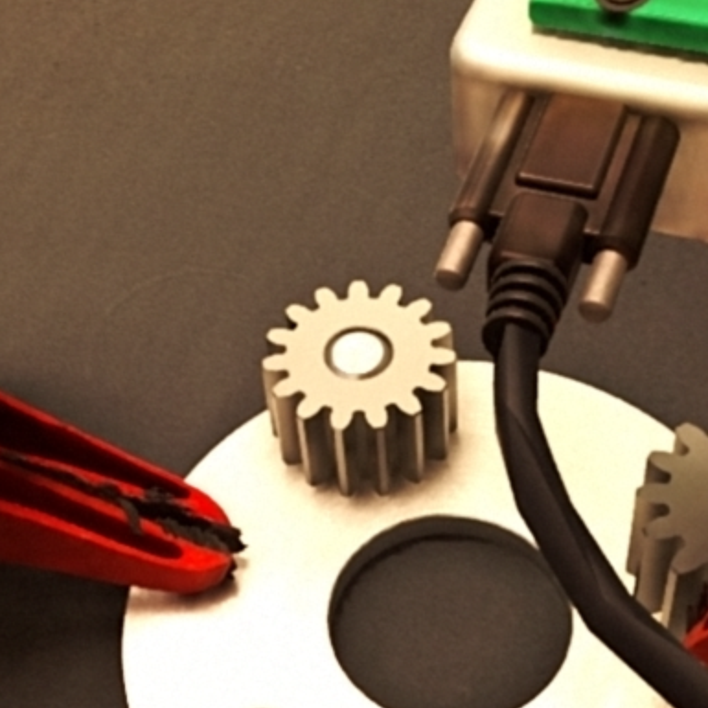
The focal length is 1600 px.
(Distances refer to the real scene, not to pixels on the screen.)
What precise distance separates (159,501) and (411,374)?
0.060 meters

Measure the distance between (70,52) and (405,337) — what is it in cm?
17.7

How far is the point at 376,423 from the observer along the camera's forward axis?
1.098ft

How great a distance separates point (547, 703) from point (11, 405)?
12.5 centimetres

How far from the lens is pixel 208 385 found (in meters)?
0.387

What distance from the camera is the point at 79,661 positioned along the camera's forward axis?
0.340 metres

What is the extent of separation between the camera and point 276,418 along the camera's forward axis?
0.347m

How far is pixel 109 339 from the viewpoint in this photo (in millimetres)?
398

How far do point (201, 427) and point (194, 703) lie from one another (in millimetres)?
77

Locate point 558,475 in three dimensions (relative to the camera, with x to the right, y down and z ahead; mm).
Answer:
(21, 13, 167)

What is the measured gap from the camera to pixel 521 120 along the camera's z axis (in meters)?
0.203

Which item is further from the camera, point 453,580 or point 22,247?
point 22,247

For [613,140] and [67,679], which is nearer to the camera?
[613,140]

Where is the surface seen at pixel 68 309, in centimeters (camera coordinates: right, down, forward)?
(-7.3, -1.1, 40.5)

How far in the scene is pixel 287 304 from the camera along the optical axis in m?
0.402

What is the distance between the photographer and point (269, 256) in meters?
0.413

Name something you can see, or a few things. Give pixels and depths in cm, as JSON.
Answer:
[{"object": "gear", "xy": [313, 403], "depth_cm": 33.9}]
